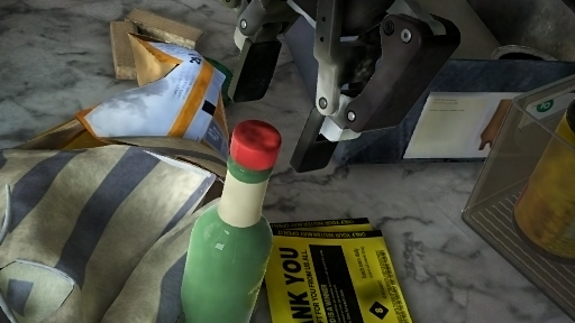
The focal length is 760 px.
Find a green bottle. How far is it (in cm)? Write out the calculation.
Location: (224, 267)
Edges: (191, 236), (271, 251)
Size in pixels = sqrt((271 - 191)^2 + (251 - 236)^2) = 81 px
Real size ≈ 4.8 cm
Depth = focal length * real size / size in pixels = 760 * 4.8 / 81 = 45.0 cm
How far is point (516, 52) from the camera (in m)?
0.76
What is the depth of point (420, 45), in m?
0.30
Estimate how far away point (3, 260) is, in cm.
44.6
